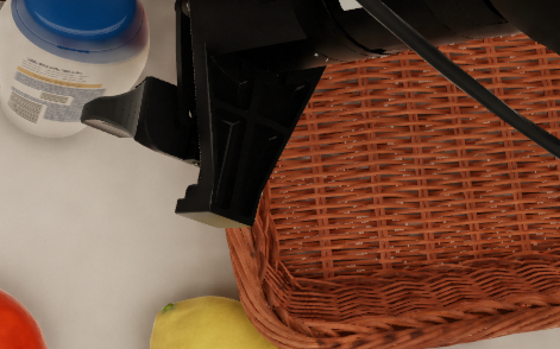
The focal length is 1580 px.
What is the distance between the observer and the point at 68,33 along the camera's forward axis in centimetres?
58.0

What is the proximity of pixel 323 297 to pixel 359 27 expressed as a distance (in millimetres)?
260

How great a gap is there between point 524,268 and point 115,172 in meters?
0.200

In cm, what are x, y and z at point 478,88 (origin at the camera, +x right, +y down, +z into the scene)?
(5.5, -2.4, 43.7)

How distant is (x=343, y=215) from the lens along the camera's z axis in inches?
29.66

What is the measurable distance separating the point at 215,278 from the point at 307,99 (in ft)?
0.704

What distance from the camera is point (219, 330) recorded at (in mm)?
688

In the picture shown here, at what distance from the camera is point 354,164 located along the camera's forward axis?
76.1cm

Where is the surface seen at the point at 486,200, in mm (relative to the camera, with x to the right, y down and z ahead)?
(101, 12, 773)

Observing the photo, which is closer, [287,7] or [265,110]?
[287,7]

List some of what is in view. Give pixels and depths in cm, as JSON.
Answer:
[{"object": "white shampoo bottle", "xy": [76, 24], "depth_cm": 58.1}]

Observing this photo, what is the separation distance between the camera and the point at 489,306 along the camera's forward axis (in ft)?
2.319

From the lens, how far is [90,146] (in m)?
0.748

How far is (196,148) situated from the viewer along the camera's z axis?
542mm

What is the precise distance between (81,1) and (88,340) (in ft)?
0.677

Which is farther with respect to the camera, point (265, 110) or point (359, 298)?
point (359, 298)

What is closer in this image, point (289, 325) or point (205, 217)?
point (205, 217)

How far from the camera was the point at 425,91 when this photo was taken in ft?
2.599
